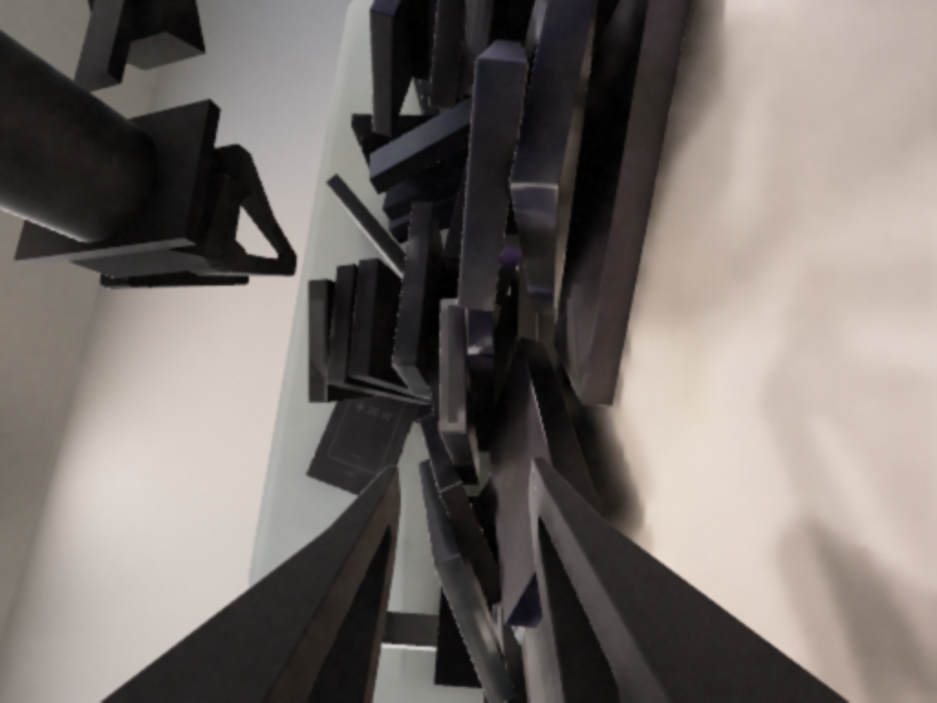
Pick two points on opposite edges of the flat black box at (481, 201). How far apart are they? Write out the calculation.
True span ≈ 12.4 cm
Endpoints: (467, 307), (505, 40)
Span in pixels = sqrt((505 - 467)^2 + (307 - 40)^2) = 270 px
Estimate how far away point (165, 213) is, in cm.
17.0
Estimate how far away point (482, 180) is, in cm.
15.4
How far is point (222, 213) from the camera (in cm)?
19.5
